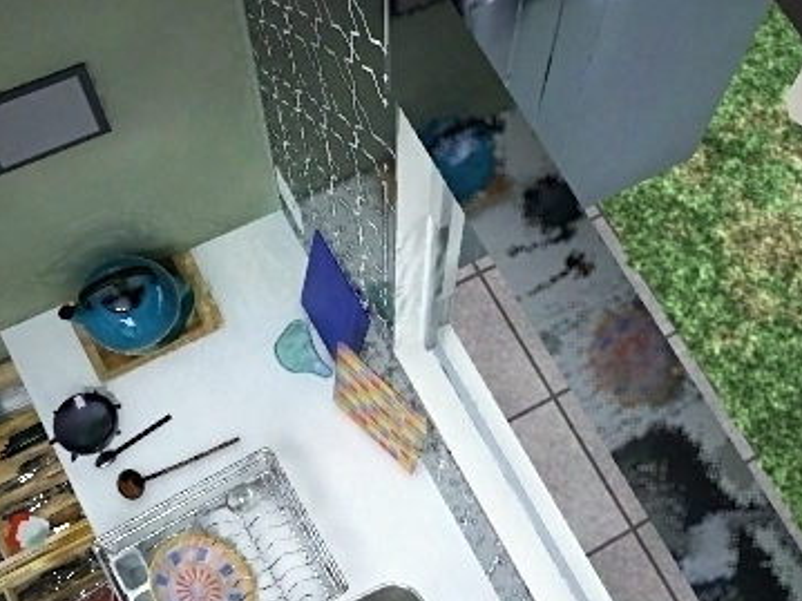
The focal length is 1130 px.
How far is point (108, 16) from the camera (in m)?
1.754
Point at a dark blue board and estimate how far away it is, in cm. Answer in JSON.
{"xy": [331, 316], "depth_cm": 236.6}
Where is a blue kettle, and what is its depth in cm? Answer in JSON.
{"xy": [137, 331], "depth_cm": 230.0}
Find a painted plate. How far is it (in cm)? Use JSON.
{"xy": [191, 593], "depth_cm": 217.6}
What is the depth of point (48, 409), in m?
2.351
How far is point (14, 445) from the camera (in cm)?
247.0
